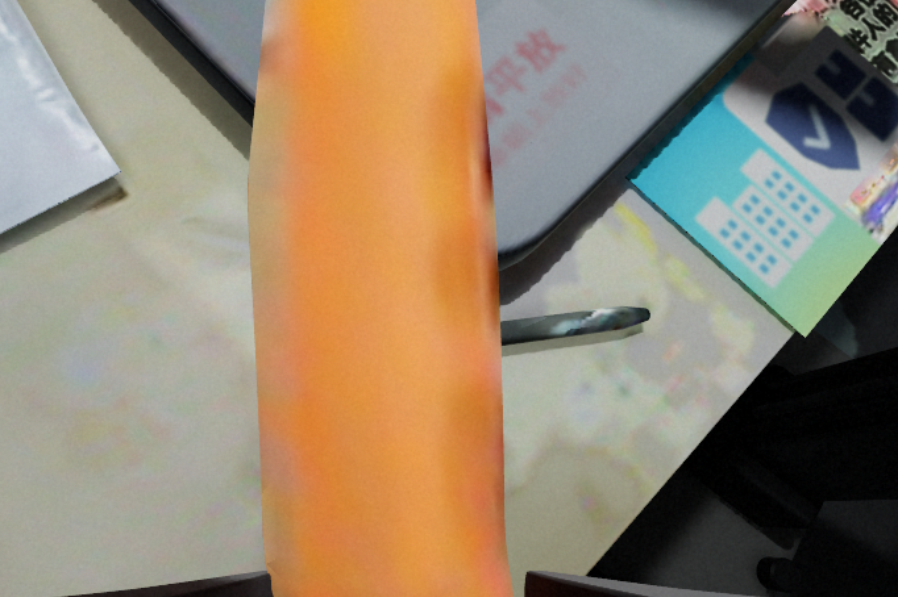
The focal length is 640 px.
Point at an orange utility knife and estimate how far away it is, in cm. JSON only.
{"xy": [340, 58], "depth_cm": 7.6}
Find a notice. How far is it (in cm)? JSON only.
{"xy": [889, 119], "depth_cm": 30.1}
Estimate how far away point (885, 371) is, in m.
0.621
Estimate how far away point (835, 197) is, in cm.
28.4
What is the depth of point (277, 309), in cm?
7.7
